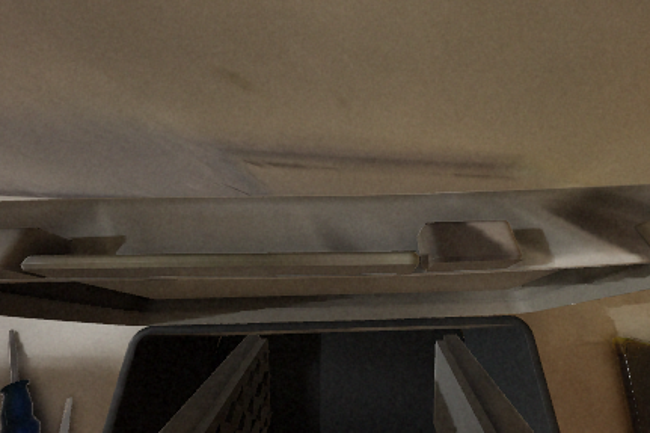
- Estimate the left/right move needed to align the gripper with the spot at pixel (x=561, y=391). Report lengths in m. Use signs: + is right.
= +0.22
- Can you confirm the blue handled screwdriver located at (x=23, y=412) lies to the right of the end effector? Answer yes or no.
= No
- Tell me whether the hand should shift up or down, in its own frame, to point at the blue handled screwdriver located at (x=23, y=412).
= down
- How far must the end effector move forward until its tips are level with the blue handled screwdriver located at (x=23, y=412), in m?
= 0.16
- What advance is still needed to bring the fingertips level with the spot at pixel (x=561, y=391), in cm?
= 18
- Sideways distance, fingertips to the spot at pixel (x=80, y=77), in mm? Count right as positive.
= -181
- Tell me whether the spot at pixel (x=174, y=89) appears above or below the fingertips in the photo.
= Above
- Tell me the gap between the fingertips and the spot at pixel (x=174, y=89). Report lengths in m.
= 0.20
